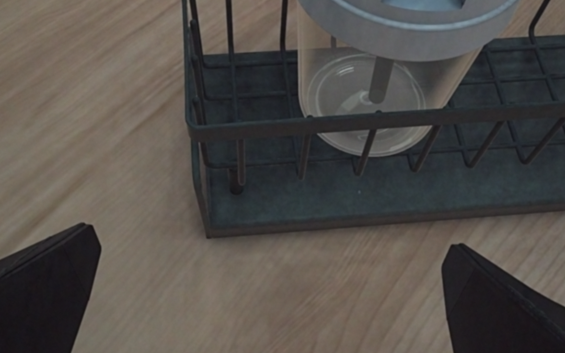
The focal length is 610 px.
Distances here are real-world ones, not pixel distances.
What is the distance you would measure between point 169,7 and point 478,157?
0.220 meters

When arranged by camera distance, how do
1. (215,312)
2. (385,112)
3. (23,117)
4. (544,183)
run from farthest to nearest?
(23,117) > (544,183) > (215,312) > (385,112)

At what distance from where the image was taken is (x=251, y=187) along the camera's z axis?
307 mm

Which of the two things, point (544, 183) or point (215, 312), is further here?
point (544, 183)

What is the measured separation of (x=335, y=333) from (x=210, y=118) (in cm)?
12.5

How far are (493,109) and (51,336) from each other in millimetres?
178

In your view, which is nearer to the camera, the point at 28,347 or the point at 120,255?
the point at 28,347

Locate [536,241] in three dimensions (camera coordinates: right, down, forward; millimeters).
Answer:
(134, 34, 320)

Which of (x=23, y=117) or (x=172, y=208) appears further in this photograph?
(x=23, y=117)

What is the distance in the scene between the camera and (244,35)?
1.241 feet

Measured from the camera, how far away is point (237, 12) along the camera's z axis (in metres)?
0.387

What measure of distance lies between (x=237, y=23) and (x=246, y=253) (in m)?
0.154

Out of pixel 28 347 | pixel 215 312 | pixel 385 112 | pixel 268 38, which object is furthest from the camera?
pixel 268 38

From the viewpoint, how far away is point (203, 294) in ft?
0.983

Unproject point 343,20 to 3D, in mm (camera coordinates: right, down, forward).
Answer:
(20, -51, 199)

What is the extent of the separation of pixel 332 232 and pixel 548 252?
0.114m

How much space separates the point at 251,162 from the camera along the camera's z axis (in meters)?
0.282

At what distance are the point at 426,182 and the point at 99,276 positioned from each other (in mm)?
173

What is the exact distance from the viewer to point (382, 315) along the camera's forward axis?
29.8 centimetres

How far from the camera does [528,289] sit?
4.43 inches

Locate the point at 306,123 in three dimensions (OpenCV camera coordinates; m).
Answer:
(0.009, -0.020, 0.228)

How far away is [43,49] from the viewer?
0.367 metres

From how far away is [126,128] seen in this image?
1.125ft
